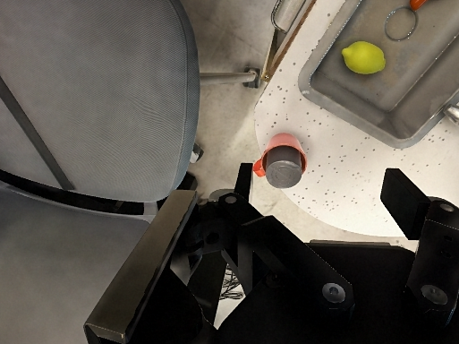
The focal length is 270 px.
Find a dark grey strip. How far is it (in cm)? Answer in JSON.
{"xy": [22, 122], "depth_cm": 49.9}
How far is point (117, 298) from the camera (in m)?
0.07
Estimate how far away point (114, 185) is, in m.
0.57
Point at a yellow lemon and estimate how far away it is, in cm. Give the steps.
Position in the image: (364, 52)
Edges: (358, 41), (369, 73)
Apparent size = sqrt((369 - 358)^2 + (73 - 41)^2) = 34 px
Physical size: about 4.2 cm
Distance = focal length * physical size / apparent size = 270 * 4.2 / 34 = 33.4 cm
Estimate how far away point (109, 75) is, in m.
0.45
